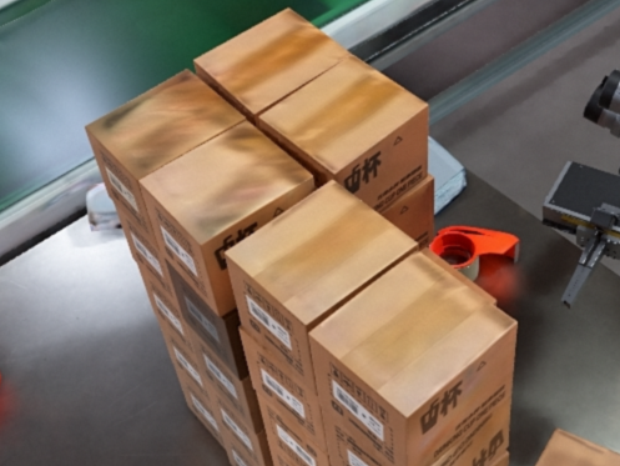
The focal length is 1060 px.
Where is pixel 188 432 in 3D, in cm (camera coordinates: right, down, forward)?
(-19.0, 31.3, 165.1)

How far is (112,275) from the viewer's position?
188.8 cm

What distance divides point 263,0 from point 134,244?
3.806 ft

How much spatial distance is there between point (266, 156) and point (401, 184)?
18.1cm

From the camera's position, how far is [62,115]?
2193mm

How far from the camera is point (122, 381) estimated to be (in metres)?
1.73

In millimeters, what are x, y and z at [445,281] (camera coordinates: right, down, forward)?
(130, 47, 1026)

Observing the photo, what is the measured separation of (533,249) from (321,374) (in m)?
0.89

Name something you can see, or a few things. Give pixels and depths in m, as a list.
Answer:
- orange tape dispenser (487, 242): 1.777 m

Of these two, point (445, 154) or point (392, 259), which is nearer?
point (392, 259)

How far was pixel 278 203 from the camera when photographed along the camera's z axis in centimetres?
112.9

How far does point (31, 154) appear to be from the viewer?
6.963 ft

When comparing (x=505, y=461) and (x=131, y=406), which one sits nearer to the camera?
(x=505, y=461)

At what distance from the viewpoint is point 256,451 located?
1409 millimetres

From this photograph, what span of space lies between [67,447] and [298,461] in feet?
1.71

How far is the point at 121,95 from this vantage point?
2216mm

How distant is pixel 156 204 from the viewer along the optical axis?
1.15m

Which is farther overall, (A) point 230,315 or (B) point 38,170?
(B) point 38,170
